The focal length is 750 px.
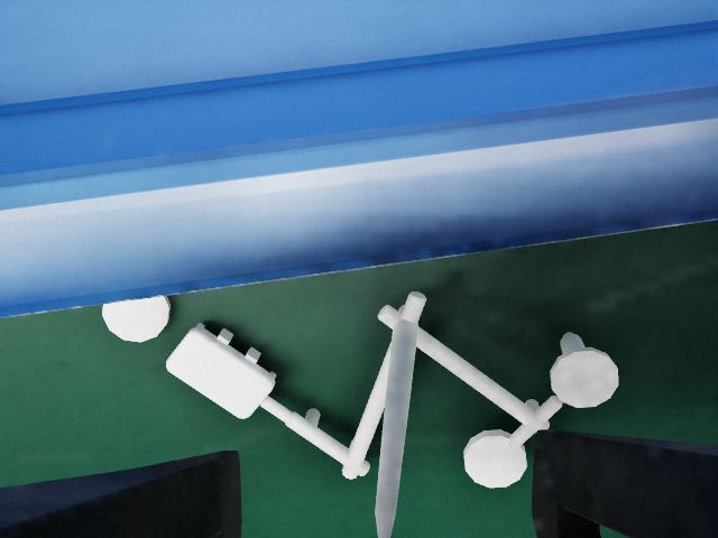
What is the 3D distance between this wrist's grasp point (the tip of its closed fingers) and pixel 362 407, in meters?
0.07

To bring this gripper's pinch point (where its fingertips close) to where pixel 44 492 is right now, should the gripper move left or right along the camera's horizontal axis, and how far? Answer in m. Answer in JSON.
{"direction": "left", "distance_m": 0.031}

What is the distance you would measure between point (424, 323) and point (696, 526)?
121mm

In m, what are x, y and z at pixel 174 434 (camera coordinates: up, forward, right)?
(-0.041, 0.185, -0.045)

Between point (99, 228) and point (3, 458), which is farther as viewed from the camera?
point (3, 458)

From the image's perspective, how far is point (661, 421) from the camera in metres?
0.20

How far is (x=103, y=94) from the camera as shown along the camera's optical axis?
15.5 centimetres

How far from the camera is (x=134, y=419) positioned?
183 mm

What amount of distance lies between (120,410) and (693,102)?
0.14 metres

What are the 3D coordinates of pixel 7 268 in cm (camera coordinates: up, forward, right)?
(0.0, 8.9, -4.1)

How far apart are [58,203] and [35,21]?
8.2 centimetres

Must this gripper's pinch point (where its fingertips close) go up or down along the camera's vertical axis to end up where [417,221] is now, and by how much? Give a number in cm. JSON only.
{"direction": "up", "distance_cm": 3.9}

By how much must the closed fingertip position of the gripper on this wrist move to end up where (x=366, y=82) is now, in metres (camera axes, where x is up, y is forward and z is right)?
(0.068, 0.023, -0.003)

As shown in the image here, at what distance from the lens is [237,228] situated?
0.09 metres

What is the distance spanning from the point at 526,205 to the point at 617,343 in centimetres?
11.0

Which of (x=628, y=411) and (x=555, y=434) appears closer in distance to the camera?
(x=555, y=434)

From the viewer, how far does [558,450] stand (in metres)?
0.10

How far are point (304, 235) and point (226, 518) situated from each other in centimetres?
4.2

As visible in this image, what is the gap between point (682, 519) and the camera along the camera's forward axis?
67 mm

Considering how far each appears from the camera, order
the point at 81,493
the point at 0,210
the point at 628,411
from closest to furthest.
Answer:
the point at 81,493, the point at 0,210, the point at 628,411

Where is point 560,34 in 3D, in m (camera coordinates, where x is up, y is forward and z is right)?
(0.050, 0.161, 0.043)

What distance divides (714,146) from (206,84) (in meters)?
0.10

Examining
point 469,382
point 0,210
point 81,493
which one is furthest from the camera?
point 469,382

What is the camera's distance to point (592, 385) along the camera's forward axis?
0.549ft

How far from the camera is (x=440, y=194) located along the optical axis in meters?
0.09

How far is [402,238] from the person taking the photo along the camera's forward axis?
93 mm

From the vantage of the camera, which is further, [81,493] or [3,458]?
[3,458]
